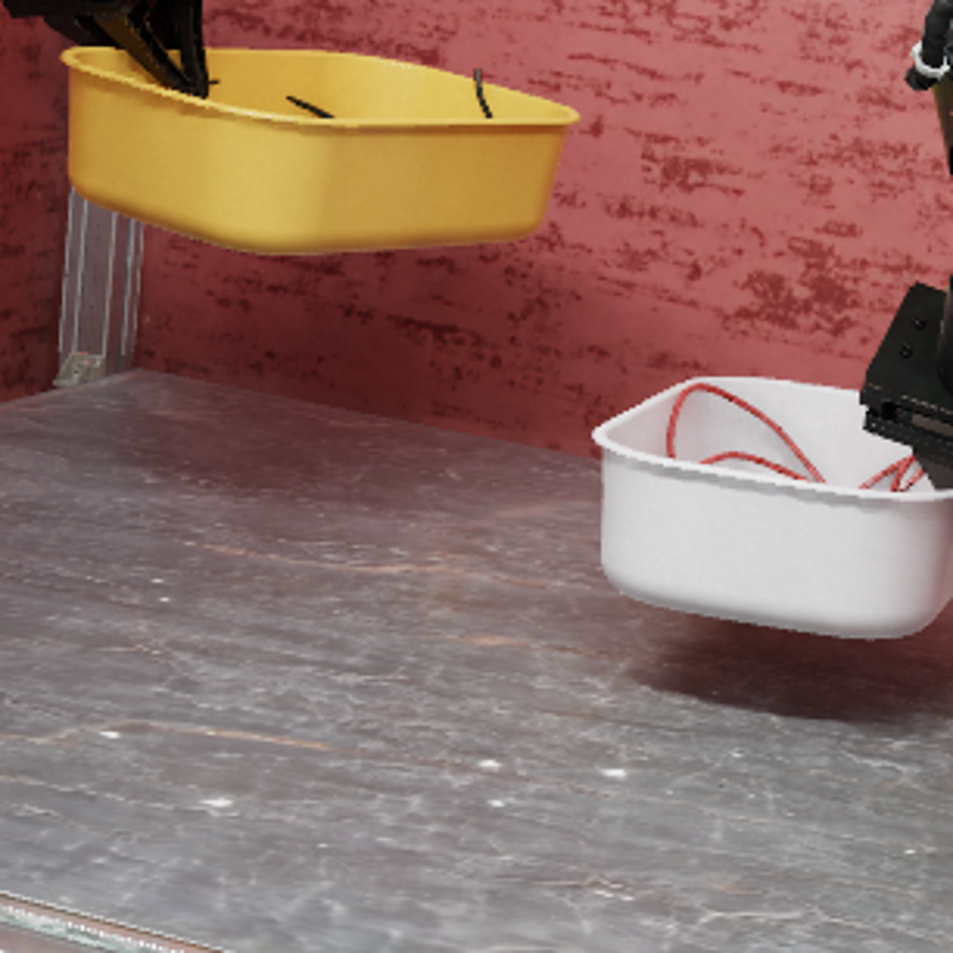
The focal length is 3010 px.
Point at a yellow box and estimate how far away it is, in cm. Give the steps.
Pixel: (238, 179)
Opposite edges: (68, 149), (559, 156)
Span in pixels = √((559 − 68)² + (156 − 149)²) = 491 px
Physical span ≈ 23.3 cm
Depth = focal length × physical span ÷ span in pixels = 3010 × 23.3 ÷ 491 = 142.8 cm
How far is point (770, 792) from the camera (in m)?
1.169
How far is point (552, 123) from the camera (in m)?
1.448
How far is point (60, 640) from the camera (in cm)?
124.6
